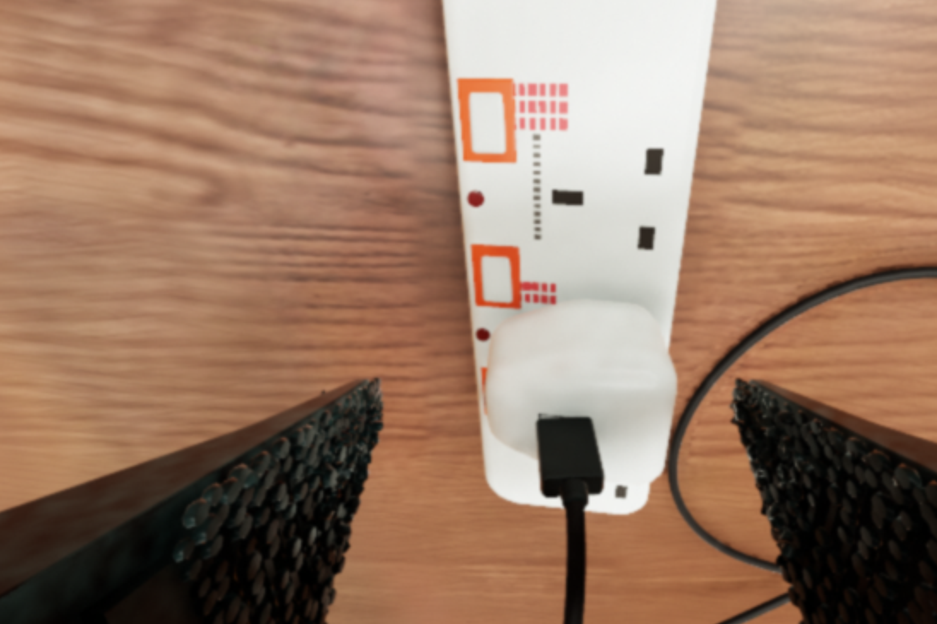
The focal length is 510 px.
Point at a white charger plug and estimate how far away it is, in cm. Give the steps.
Position in the image: (633, 404)
Endpoints: (485, 372), (675, 401)
Span in the image = √((675 - 485)² + (401 - 372)²) = 192 px
True span ≈ 4.9 cm
Depth = focal length · true span / span in the image = 510 · 4.9 / 192 = 13.0 cm
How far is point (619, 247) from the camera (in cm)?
14.4
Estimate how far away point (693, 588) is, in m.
0.280
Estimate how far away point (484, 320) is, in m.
0.163
